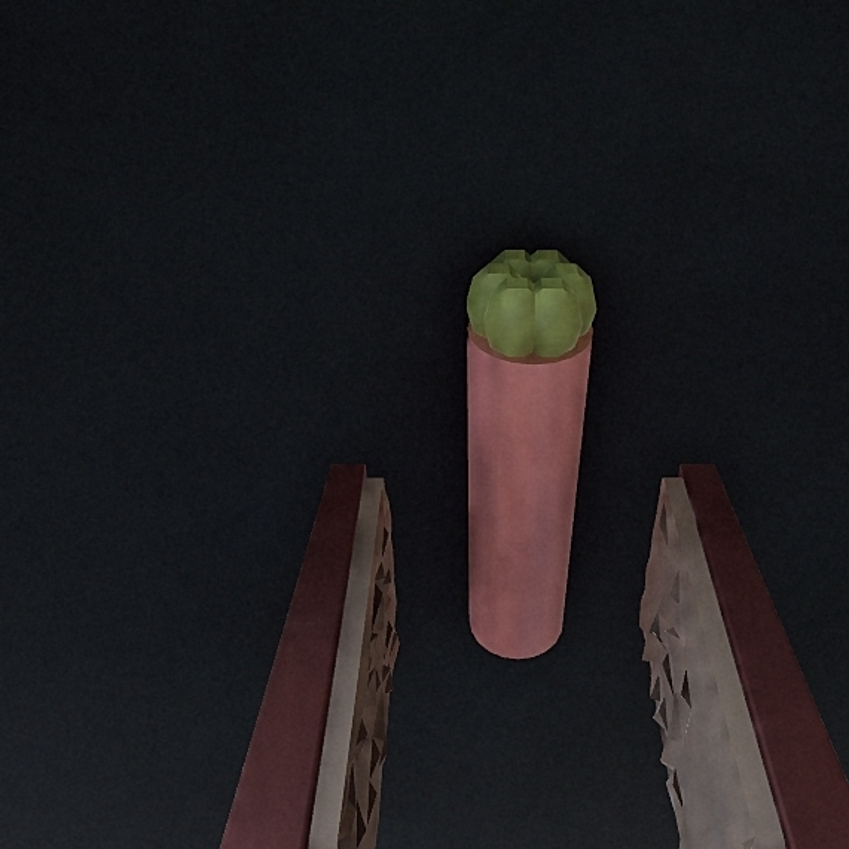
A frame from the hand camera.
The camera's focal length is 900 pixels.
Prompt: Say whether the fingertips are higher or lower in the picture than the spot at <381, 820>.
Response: Higher.

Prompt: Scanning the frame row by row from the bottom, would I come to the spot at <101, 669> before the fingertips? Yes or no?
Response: Yes.

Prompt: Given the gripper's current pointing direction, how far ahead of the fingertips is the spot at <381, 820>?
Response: 1.8 cm.

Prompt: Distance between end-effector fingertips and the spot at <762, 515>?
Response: 4.0 cm.

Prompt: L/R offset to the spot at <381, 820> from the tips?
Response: Left 2.2 cm.

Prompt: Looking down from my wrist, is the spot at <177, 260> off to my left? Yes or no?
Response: Yes.

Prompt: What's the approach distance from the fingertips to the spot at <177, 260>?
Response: 1.5 cm.

